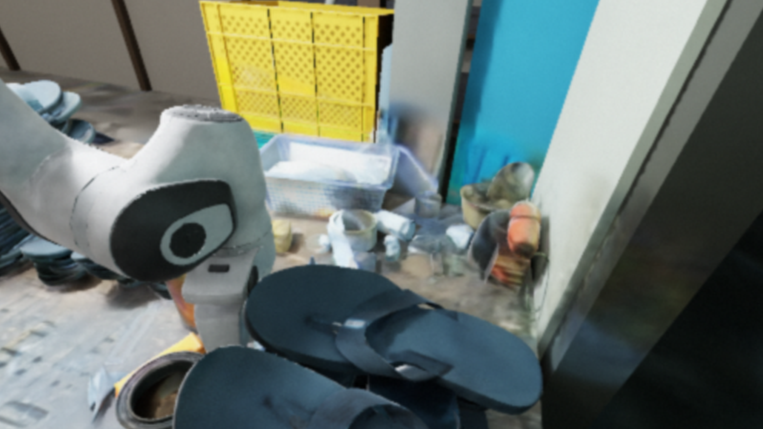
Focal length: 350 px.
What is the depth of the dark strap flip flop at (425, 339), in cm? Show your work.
Actual size ≈ 28.3 cm
Opposite edges: (247, 295), (541, 368)
Apparent size = √((541 - 247)² + (368 - 295)²) = 303 px
Distance from the camera = focal length · actual size / apparent size = 350 · 28.3 / 303 = 32.7 cm
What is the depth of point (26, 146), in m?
0.280
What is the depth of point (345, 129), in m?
0.975
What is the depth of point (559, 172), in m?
0.661
